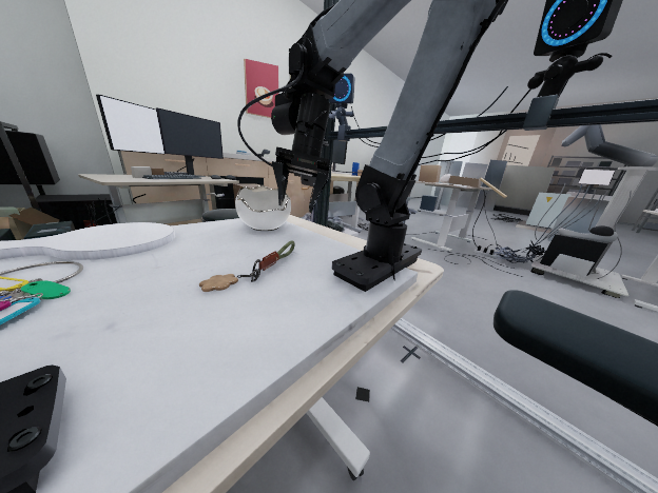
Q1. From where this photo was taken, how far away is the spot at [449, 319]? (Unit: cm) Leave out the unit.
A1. 122.7

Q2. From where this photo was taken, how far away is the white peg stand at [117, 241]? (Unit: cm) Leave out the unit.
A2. 35.6

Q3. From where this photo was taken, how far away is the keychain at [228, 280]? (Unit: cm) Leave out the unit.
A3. 28.4

